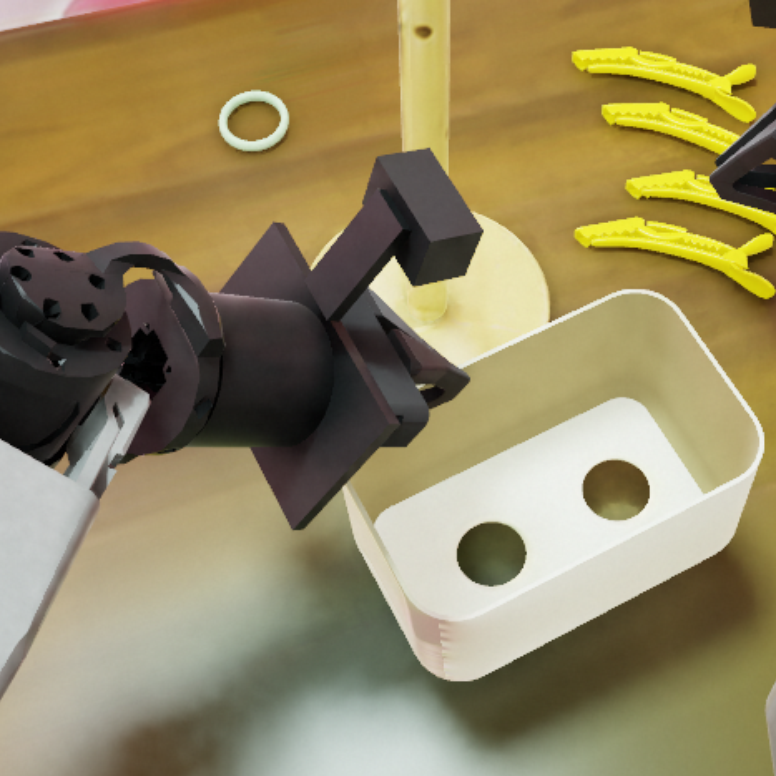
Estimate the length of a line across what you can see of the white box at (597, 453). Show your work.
Actual span ≈ 17.7 cm
Edge pixels: (372, 572), (732, 383)
Apparent span = sqrt((732 - 372)^2 + (572 - 383)^2) = 407 px
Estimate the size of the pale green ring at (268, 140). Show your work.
Actual span ≈ 4.0 cm
Edge pixels: (219, 121), (289, 121)
Apparent span = 289 - 219 = 70 px
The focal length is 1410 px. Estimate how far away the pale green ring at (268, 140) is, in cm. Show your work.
Distance from the camera = focal length * actual span / apparent span = 1410 * 4.0 / 70 = 80.6 cm
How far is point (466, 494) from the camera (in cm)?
68.3
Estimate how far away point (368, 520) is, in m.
0.583
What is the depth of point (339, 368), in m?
0.530
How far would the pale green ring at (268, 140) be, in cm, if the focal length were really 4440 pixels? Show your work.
Distance from the camera = focal length * actual span / apparent span = 4440 * 4.0 / 70 = 253.7 cm
